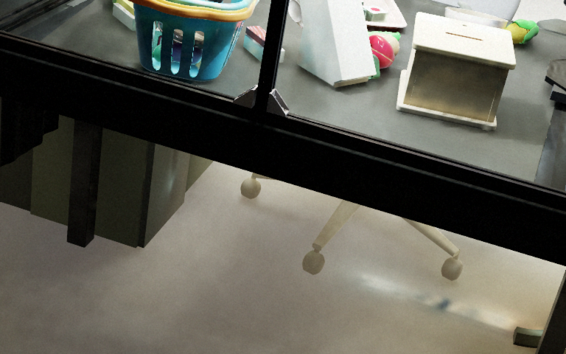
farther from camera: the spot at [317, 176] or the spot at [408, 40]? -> the spot at [408, 40]
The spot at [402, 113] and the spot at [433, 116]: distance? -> 5 cm
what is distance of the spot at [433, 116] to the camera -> 144 cm
